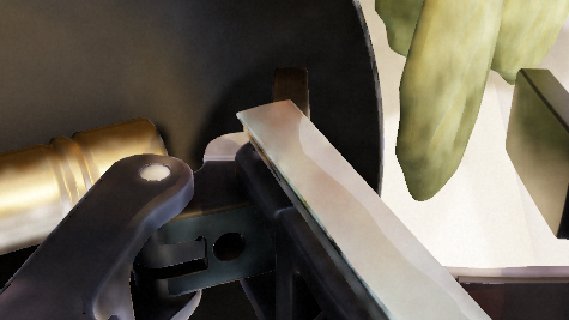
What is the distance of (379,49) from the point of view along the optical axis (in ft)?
0.856

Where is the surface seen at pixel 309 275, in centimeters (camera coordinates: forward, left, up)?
(9.4, -0.3, -1.5)

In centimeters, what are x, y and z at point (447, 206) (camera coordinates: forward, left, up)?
(29.7, -6.6, -1.9)

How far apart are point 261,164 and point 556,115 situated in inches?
2.43

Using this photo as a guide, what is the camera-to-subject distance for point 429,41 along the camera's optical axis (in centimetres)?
14.7

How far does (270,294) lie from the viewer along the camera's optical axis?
12.4 cm

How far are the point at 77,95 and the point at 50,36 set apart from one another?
0.018 m

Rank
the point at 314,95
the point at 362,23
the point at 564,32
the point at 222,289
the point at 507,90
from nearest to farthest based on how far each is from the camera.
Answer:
the point at 362,23 → the point at 314,95 → the point at 222,289 → the point at 564,32 → the point at 507,90

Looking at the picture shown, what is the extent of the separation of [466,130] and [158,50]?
9.1 cm

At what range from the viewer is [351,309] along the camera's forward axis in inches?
3.33

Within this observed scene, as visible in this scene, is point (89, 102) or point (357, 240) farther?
point (89, 102)

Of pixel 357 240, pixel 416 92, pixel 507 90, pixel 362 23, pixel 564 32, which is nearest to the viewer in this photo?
pixel 357 240

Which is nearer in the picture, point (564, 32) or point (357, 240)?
point (357, 240)

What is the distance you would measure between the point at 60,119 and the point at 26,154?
2.1 centimetres

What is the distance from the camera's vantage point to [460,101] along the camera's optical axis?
0.164 m

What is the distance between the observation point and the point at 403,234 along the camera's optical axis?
90 mm

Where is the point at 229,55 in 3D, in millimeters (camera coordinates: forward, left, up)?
(208, 16, 30)

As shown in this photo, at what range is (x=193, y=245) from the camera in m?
0.121

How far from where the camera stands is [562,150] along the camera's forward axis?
0.139m

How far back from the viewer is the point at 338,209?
9.4cm

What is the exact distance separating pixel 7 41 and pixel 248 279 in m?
0.107

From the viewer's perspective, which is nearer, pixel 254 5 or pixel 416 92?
pixel 416 92

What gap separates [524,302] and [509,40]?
0.114 meters
